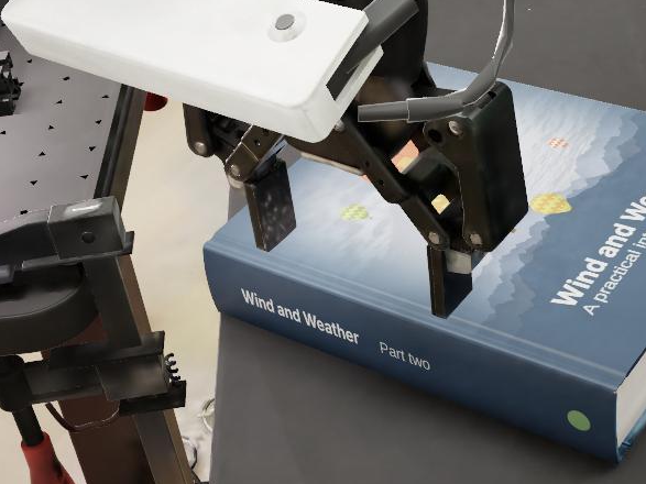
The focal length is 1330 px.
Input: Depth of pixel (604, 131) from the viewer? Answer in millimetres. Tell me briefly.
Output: Maybe 728 mm.
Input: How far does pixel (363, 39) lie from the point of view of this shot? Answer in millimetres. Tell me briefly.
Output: Roughly 383 mm.
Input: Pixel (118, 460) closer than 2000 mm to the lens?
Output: yes
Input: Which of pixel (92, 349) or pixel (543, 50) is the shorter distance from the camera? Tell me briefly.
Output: Pretty sure it's pixel (92, 349).
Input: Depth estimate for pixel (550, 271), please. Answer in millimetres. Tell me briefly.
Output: Roughly 639 mm.
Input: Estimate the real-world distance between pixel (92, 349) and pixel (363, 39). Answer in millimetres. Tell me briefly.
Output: About 398 mm.
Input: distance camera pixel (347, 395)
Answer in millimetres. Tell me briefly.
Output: Approximately 656 mm.
